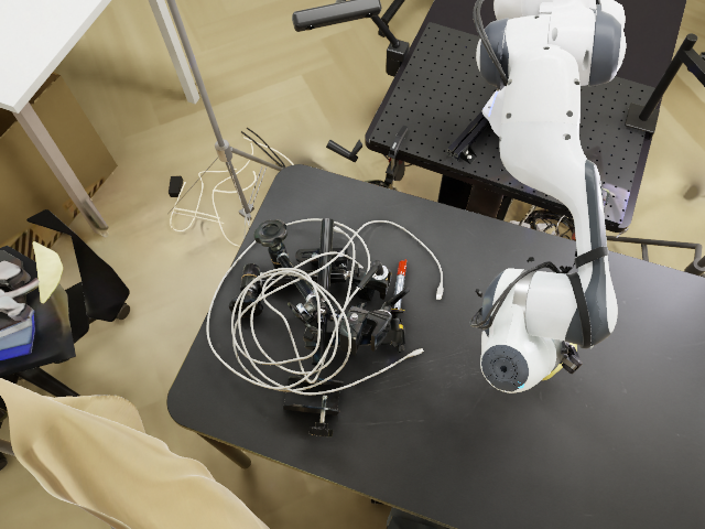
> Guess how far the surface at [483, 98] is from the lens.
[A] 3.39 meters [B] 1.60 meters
[B] 1.60 meters
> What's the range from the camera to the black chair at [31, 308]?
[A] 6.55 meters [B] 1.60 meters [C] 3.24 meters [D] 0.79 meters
[B] 1.60 meters
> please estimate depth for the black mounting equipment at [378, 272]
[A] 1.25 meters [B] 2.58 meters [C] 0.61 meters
[A] 1.25 meters
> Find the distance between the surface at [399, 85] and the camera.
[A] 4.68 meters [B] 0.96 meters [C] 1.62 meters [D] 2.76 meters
[C] 1.62 meters
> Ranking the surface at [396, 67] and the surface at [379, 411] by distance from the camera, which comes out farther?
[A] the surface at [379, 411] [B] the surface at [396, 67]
[B] the surface at [396, 67]
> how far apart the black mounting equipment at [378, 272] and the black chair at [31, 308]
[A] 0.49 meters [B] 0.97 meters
[B] 0.97 meters
